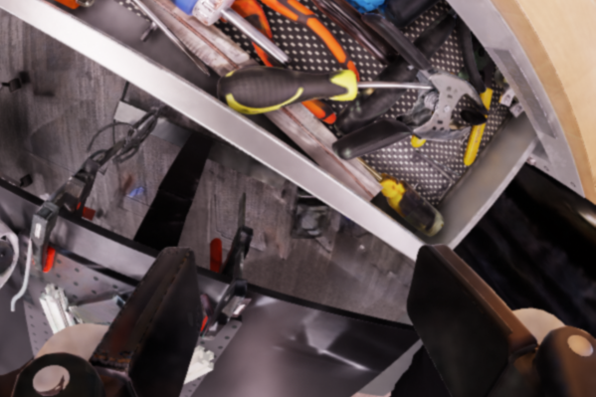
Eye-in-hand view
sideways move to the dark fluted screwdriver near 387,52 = Right by 7 cm
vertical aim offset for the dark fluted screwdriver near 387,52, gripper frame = Up by 8 cm
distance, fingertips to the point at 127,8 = 23 cm
